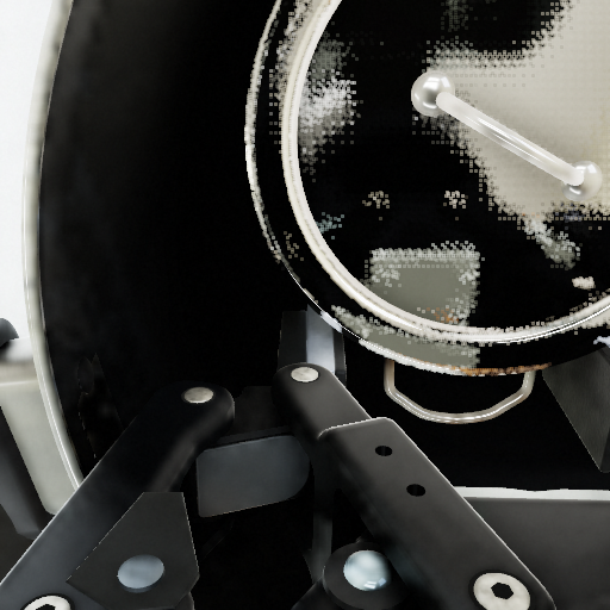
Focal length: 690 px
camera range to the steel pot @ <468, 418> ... 16.0cm
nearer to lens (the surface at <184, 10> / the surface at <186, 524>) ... the surface at <186, 524>
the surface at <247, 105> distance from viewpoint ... 11.9cm
